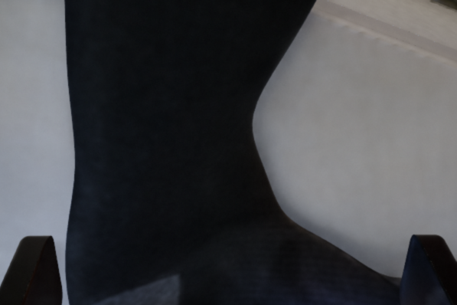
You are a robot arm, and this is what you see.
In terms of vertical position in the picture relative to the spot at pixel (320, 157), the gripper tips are further down.
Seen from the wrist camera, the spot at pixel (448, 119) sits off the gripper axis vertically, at 0.1 cm up.
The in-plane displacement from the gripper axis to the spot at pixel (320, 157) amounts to 3.8 cm to the right and 1.6 cm down.
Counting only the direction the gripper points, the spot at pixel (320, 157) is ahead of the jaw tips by 7.0 cm.
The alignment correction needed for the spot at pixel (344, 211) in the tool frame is 5.1 cm to the right and 4.3 cm down.
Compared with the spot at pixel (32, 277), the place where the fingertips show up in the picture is higher.
